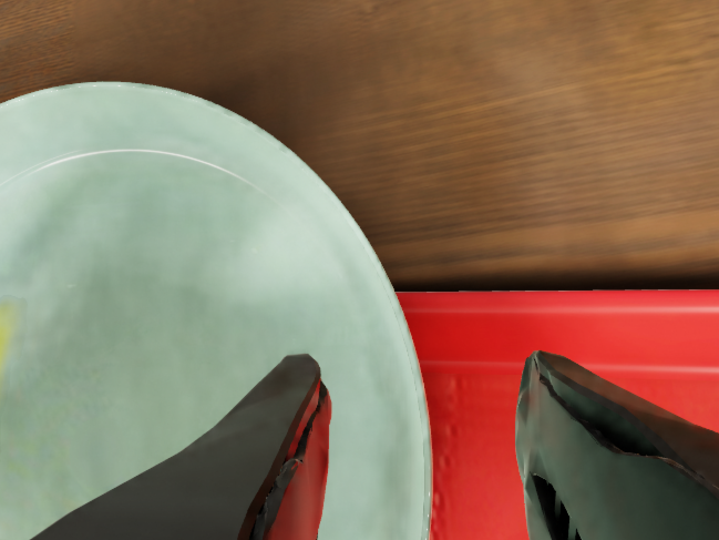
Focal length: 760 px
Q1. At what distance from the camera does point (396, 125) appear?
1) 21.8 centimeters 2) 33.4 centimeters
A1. 1)

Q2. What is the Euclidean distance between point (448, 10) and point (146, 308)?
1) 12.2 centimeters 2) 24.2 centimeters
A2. 1)

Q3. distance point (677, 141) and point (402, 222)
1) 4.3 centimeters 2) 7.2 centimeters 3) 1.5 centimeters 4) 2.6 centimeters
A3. 2)

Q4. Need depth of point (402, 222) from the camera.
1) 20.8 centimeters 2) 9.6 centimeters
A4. 1)

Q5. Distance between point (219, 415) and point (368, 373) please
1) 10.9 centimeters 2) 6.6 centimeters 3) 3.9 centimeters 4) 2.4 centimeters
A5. 3)

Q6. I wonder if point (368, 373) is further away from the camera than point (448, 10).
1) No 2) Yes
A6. 1)

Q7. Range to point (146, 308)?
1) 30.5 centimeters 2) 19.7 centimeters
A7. 2)

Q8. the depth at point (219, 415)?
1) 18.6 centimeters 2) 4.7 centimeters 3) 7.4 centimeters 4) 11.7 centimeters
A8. 1)

